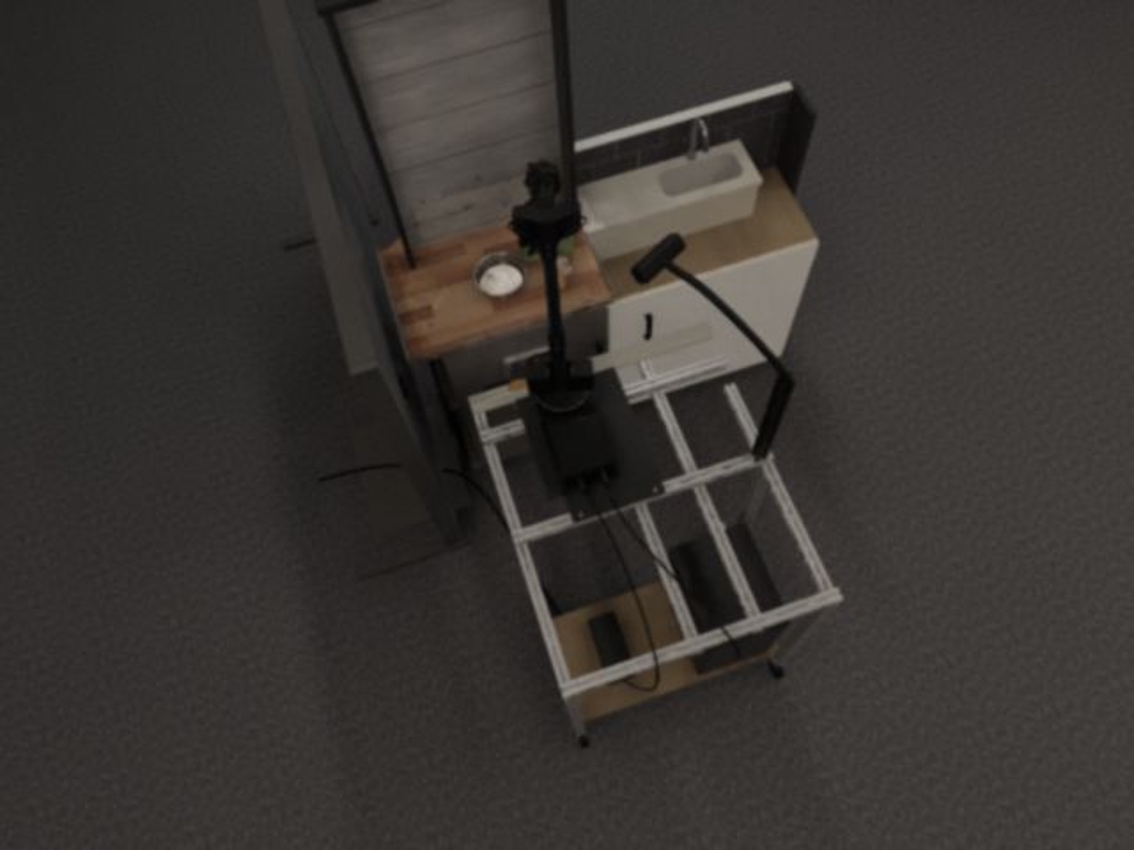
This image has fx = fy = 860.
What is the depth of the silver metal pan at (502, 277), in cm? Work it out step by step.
True span ≈ 9.8 cm
Opposite edges: (475, 282), (526, 272)
Apparent span = √((526 - 475)² + (282 - 272)²) = 52 px
Distance = focal length · true span / apparent span = 860 · 9.8 / 52 = 162.1 cm
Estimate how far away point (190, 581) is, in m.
2.020
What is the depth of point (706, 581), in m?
1.600
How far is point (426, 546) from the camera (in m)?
2.009
